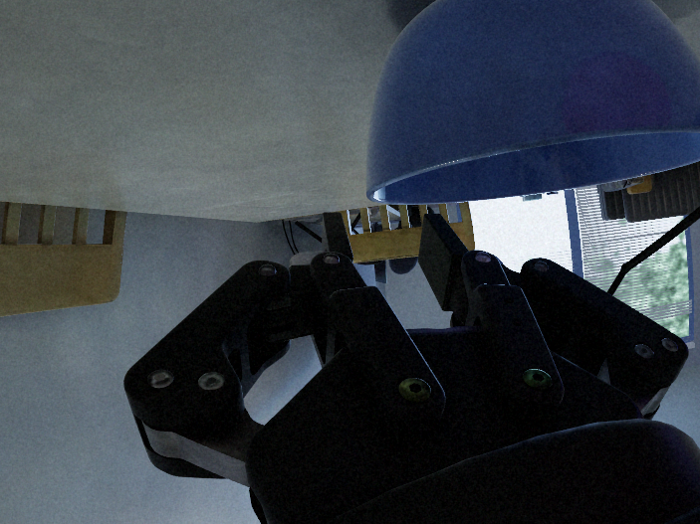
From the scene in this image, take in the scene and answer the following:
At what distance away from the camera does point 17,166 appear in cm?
26.6

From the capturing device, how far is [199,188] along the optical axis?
1.609 ft

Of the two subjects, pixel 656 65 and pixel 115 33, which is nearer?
pixel 656 65

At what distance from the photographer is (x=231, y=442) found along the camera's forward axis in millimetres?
76

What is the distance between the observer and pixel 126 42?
0.465 feet

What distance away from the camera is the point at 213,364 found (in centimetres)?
8.3

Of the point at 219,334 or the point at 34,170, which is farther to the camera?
the point at 34,170

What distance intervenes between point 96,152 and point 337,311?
27.3cm

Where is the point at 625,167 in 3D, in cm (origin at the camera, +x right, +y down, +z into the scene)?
(14.3, -4.5, 19.2)

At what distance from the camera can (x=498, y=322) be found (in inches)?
3.69

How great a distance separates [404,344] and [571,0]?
0.329 feet

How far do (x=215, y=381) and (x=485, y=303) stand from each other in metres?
0.064

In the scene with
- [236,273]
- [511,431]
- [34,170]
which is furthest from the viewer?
[34,170]

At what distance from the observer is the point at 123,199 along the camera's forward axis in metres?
0.487

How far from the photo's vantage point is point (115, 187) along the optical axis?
0.410 metres

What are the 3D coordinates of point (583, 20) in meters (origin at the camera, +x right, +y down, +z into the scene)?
(0.063, -0.061, 0.091)

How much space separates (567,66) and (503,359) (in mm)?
71
